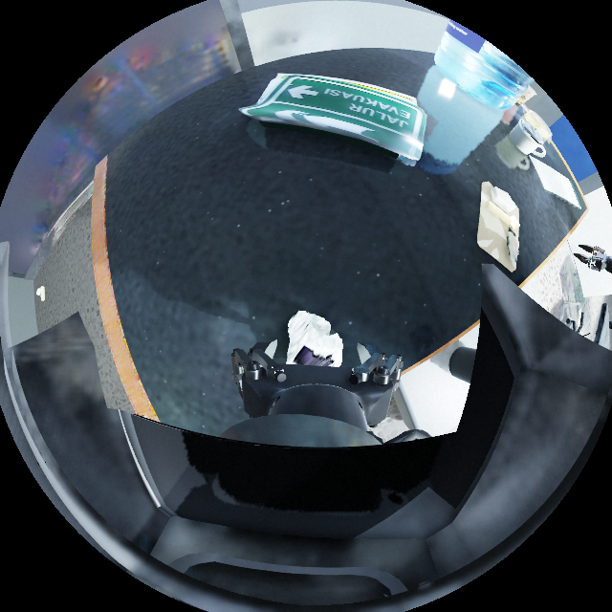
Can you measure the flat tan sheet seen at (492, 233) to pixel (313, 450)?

40.4 centimeters

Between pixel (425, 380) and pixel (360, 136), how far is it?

79.8 centimeters

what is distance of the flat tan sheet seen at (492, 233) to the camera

25.3 centimeters

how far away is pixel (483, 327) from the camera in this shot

1.4 centimeters

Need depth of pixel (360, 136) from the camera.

24.3 centimeters

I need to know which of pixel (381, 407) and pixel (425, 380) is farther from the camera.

Pixel (425, 380)

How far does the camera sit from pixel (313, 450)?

1.5 centimeters

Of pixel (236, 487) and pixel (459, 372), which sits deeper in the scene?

Pixel (459, 372)

